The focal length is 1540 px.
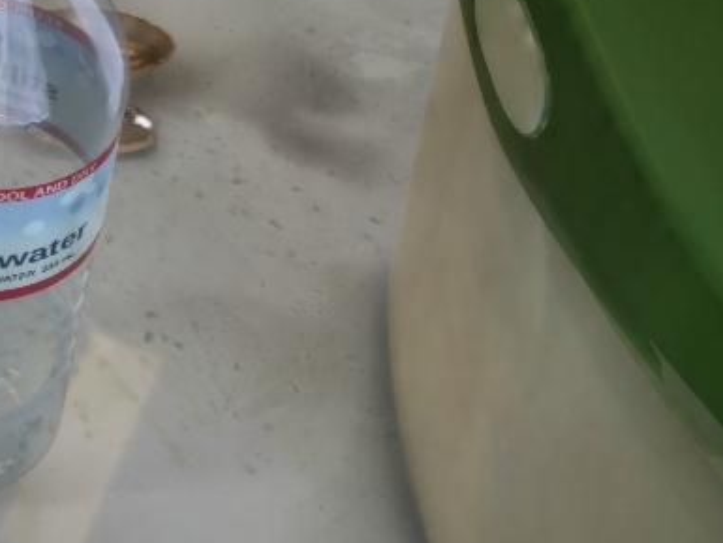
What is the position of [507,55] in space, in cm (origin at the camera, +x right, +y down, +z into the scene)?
(3.1, -4.5, 32.2)

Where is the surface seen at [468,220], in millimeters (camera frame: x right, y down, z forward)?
(28, -13, 397)

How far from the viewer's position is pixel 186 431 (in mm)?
477

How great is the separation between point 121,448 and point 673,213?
0.239 meters

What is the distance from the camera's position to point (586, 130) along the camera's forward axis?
29.7 centimetres

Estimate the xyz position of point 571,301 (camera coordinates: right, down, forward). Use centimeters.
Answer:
(4.5, 0.6, 32.7)

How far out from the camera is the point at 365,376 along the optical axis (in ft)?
1.660

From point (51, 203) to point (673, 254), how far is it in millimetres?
147

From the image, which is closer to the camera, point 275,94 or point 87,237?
point 87,237

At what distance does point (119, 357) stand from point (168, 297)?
3.0 centimetres

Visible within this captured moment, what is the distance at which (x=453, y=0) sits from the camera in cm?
43.7

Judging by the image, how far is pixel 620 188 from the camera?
0.944ft

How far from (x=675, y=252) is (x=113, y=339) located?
256mm

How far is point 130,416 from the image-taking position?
0.475 m

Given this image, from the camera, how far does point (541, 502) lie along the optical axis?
14.49 inches

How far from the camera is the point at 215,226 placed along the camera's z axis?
530mm

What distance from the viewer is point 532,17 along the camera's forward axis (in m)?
0.315

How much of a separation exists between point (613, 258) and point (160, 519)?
0.210 metres

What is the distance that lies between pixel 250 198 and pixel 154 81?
62 millimetres
